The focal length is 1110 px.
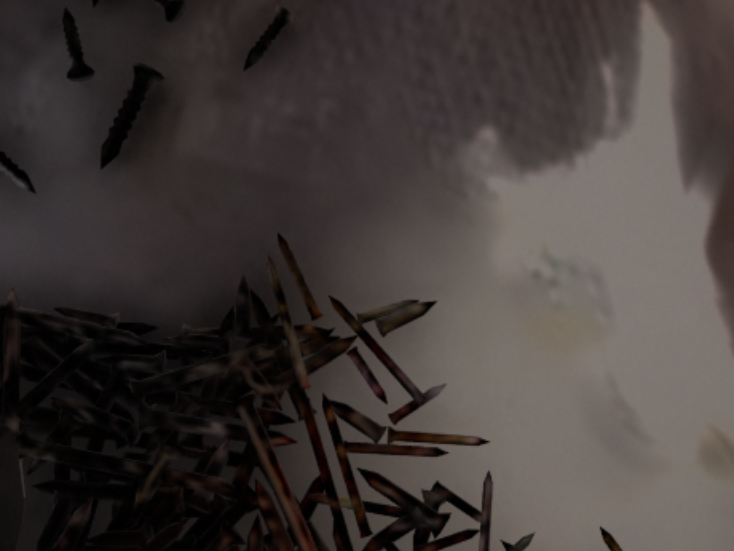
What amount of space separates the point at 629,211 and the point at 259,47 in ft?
0.257

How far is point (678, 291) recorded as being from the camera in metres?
0.208

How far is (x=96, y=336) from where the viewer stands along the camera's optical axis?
196 mm

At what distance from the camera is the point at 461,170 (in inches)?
8.40

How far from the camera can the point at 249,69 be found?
0.217 meters

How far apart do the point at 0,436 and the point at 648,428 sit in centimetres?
13.2

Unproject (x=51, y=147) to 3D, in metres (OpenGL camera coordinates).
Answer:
(-0.060, 0.024, -0.212)

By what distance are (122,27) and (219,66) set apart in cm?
2.1

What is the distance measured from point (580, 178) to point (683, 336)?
0.036m

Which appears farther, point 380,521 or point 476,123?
point 476,123

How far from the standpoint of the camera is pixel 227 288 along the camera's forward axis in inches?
8.10

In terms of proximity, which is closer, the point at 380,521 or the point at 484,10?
the point at 380,521

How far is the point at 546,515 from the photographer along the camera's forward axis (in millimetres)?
197

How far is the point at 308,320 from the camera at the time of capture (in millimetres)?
205

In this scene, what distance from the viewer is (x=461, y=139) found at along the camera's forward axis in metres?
0.215

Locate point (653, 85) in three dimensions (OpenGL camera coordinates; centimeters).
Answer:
(5.7, 3.8, -21.9)

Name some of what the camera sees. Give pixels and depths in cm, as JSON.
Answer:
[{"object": "thick black screw", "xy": [152, 79], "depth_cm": 21.0}]

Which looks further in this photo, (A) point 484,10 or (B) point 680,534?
(A) point 484,10
